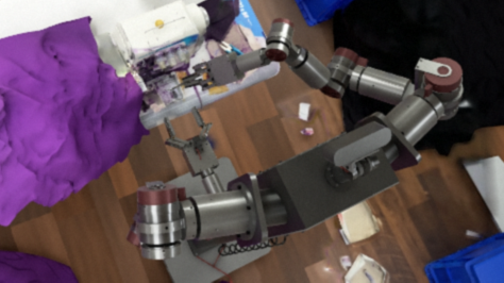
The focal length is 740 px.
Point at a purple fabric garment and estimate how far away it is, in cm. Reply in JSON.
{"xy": [5, 146], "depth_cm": 202.1}
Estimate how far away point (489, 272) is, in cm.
280.6
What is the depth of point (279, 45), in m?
1.987
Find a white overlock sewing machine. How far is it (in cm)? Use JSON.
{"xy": [127, 36], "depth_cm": 208.4}
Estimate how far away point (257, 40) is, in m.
2.420
